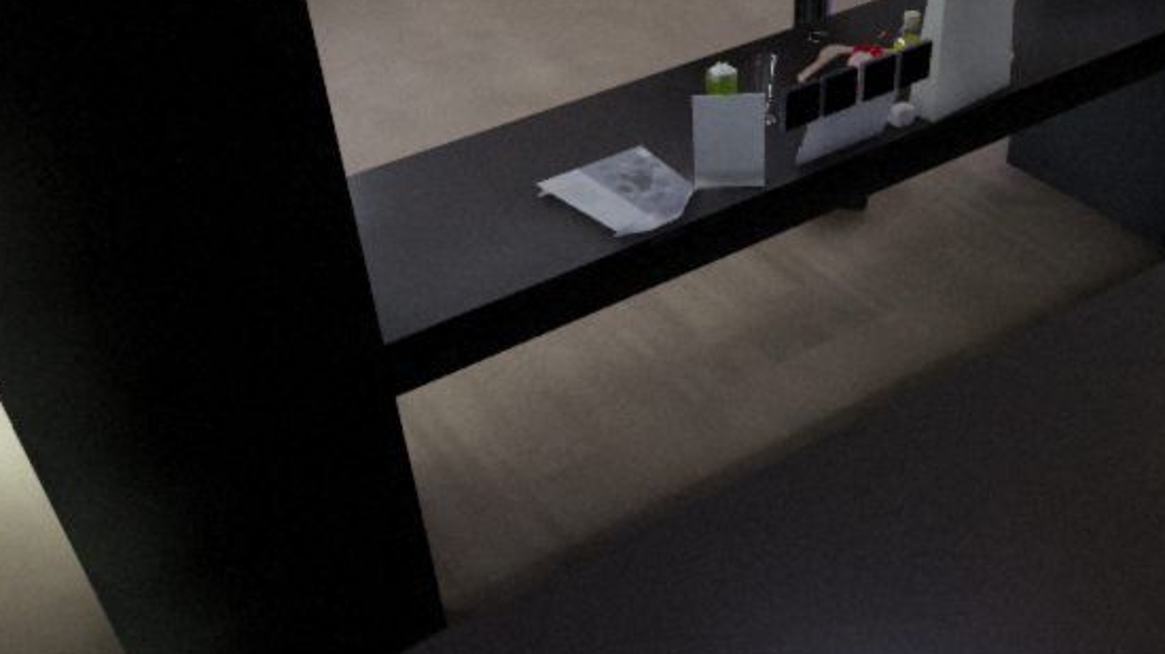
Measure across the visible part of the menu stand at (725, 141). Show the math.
True size ~ 14.4 cm
Edge pixels: (695, 141), (764, 141)
Size in pixels = 764 - 695 = 69 px
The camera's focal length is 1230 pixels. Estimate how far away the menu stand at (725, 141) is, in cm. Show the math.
Distance = focal length * true size / size in pixels = 1230 * 14.4 / 69 = 256.7 cm
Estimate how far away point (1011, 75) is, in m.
2.96
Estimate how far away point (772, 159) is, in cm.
271.5
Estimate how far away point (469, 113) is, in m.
4.54
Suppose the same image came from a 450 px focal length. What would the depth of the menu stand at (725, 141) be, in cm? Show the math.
Distance = focal length * true size / size in pixels = 450 * 14.4 / 69 = 93.9 cm
